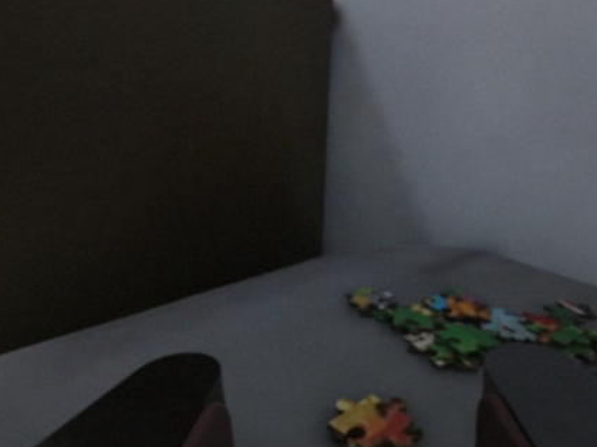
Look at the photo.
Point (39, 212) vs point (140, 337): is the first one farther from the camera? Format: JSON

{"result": true}

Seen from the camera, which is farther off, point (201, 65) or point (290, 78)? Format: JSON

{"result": "point (290, 78)"}

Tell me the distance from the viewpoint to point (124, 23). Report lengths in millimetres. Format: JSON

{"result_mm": 386}

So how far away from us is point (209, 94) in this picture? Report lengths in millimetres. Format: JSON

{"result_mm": 446}

